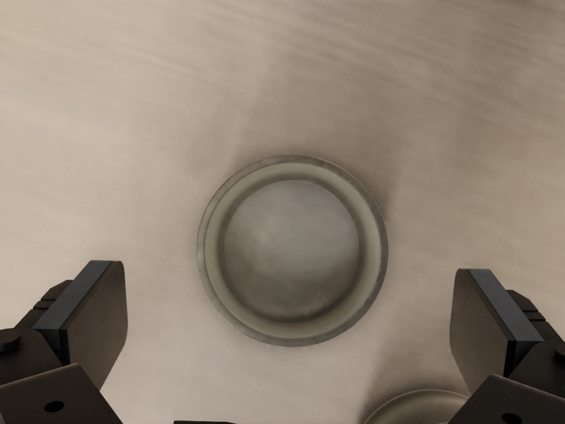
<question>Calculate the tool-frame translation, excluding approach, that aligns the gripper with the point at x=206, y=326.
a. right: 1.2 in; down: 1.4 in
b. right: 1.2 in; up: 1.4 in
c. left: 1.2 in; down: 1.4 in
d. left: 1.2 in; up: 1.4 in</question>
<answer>c</answer>
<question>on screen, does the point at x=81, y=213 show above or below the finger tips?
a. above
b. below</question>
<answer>a</answer>
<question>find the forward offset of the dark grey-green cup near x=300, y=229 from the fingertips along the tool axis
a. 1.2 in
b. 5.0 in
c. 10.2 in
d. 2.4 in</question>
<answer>d</answer>
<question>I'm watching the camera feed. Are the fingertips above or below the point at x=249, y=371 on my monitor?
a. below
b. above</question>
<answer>b</answer>
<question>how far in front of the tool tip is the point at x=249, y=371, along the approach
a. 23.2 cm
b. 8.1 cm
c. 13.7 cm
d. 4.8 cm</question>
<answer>d</answer>
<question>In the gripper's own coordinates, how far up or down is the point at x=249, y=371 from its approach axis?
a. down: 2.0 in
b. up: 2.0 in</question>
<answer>a</answer>
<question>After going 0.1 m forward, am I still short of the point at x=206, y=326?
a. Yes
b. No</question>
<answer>b</answer>
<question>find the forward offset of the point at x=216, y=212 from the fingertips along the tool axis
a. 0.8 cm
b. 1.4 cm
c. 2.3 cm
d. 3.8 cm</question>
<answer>d</answer>
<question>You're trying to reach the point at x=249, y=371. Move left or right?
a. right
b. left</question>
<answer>b</answer>
